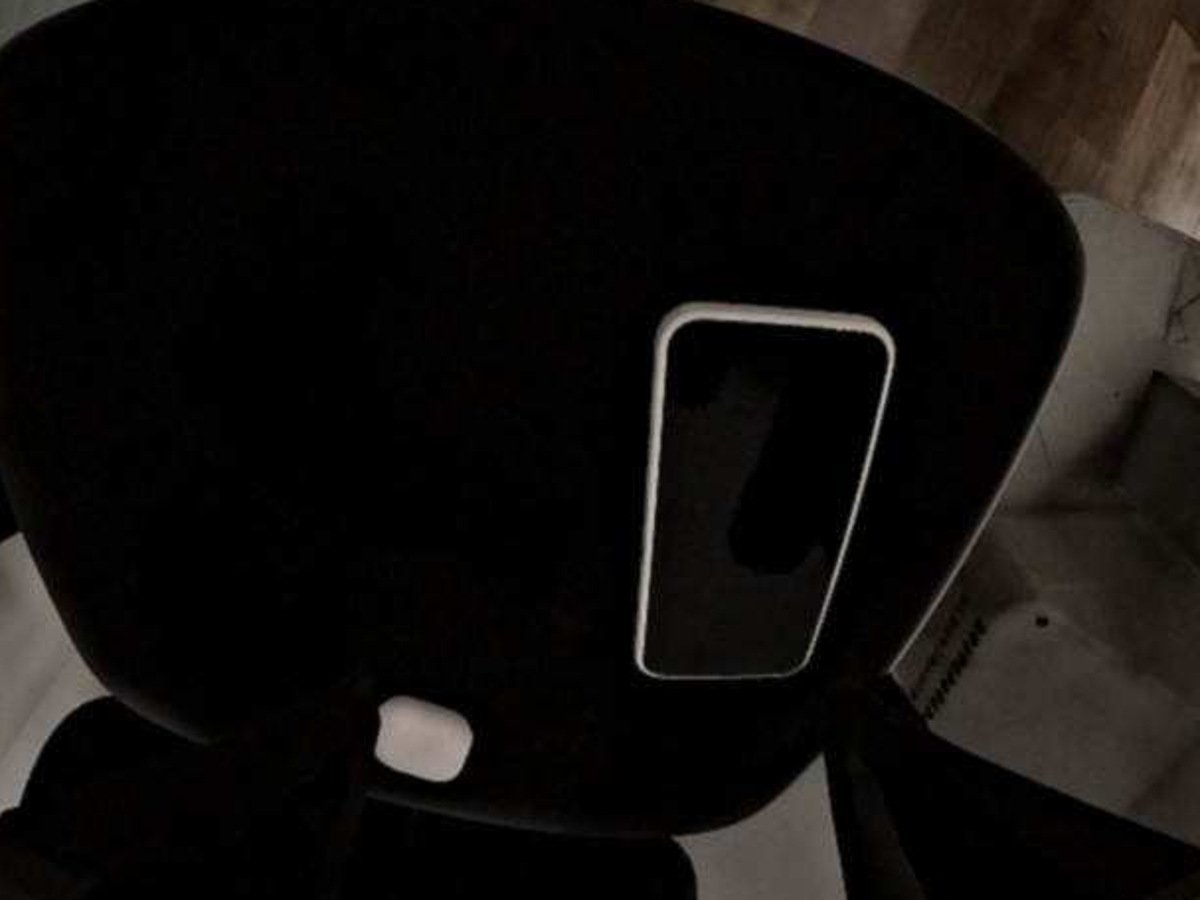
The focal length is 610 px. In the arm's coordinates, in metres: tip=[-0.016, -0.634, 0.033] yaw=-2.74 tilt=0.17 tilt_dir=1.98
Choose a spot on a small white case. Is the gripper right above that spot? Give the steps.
Small white case: pixel (412, 744)
Where the gripper would land: (613, 427)
Gap right in the image: about -0.098 m
Gap up in the image: about -0.175 m
Image right, in the arm's axes = (cos(yaw), sin(yaw)) = (cos(-2.74), sin(-2.74)) = (-0.920, -0.391)
Image up, in the arm's axes = (-sin(yaw), cos(yaw)) = (0.391, -0.920)
Move = gap right * image right + gap up * image up = -0.098 * (-0.920, -0.391) + (-0.175) * (0.391, -0.920) = (0.022, 0.199) m
Goal = tip + move = (-0.016, -0.634) + (0.022, 0.199) = (0.006, -0.435) m
Length of the move = sqrt(0.022^2 + 0.199^2) = 0.200 m
Lined up (within 0.02 m)? 0.200 >= 0.02, so no
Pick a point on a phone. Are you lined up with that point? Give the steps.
Phone: pixel (797, 455)
Where the gripper would land: (613, 427)
Gap right in the image: about 0.063 m
Gap up in the image: about -0.002 m
Image right, in the arm's axes = (cos(yaw), sin(yaw)) = (cos(-2.74), sin(-2.74)) = (-0.920, -0.391)
Image up, in the arm's axes = (-sin(yaw), cos(yaw)) = (0.391, -0.920)
Move = gap right * image right + gap up * image up = 0.063 * (-0.920, -0.391) + (-0.002) * (0.391, -0.920) = (-0.059, -0.023) m
Goal = tip + move = (-0.016, -0.634) + (-0.059, -0.023) = (-0.075, -0.657) m
Length of the move = sqrt((-0.059)^2 + (-0.023)^2) = 0.063 m
Lined up (within 0.02 m)? 0.063 >= 0.02, so no
